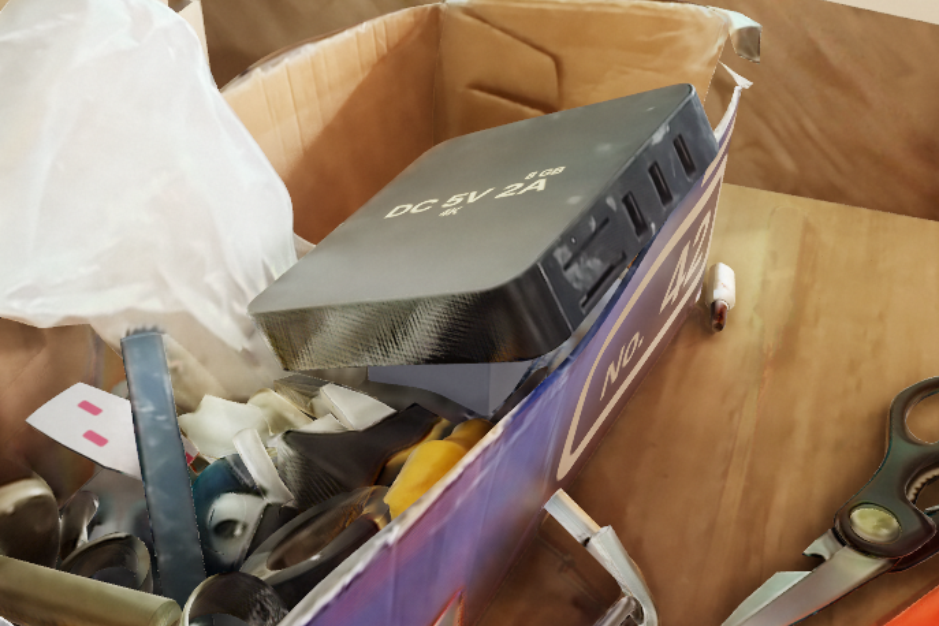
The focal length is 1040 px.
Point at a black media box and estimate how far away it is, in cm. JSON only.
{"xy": [431, 276], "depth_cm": 27.6}
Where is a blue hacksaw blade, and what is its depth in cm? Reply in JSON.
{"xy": [151, 397], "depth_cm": 31.0}
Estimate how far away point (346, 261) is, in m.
0.32
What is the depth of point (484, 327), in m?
0.26
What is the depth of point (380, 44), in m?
0.43
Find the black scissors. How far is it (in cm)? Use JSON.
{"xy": [882, 532], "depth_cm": 33.8}
